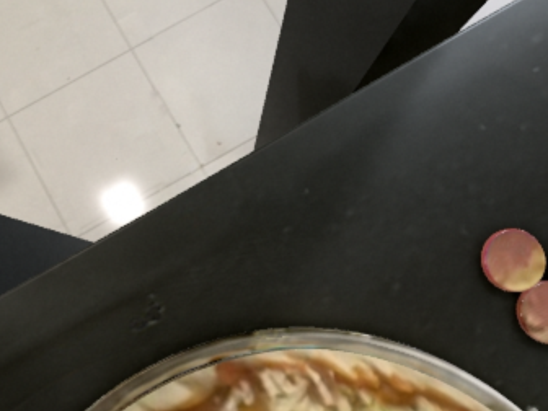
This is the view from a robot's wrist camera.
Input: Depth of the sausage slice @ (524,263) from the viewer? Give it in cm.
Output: around 20.9 cm
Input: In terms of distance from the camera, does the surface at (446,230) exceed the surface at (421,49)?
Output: nope
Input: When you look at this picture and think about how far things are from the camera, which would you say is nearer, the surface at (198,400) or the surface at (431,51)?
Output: the surface at (198,400)
